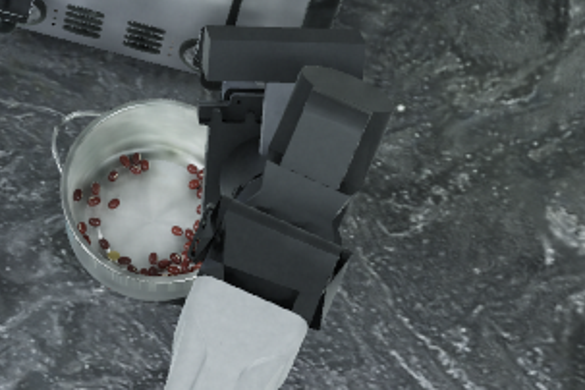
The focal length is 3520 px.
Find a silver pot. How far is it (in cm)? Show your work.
Location: (139, 205)
Opposite edges: (128, 102), (128, 296)
Size in the image = 296 - 102 = 194 px
Physical size ≈ 11.9 cm
Distance = focal length * physical size / size in the image = 3520 * 11.9 / 194 = 215.9 cm
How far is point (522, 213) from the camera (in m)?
2.26
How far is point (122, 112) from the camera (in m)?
2.17
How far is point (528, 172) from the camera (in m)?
2.27
